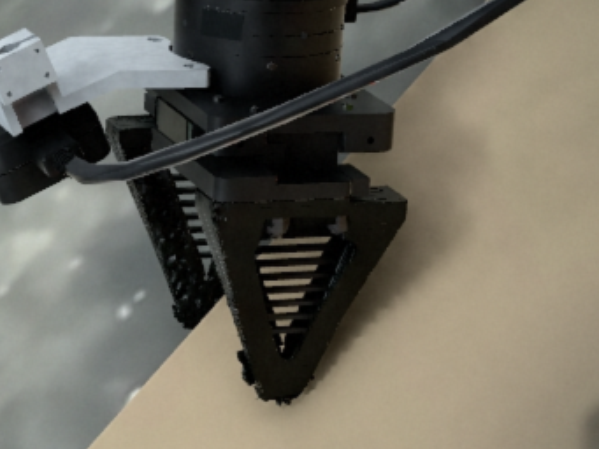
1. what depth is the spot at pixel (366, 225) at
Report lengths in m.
Approximately 1.061 m
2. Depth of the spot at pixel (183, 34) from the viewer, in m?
Approximately 1.081 m
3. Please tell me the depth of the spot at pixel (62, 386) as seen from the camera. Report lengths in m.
Approximately 1.198 m
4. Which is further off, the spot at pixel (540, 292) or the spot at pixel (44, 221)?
The spot at pixel (44, 221)
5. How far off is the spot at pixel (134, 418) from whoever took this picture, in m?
Approximately 1.132 m
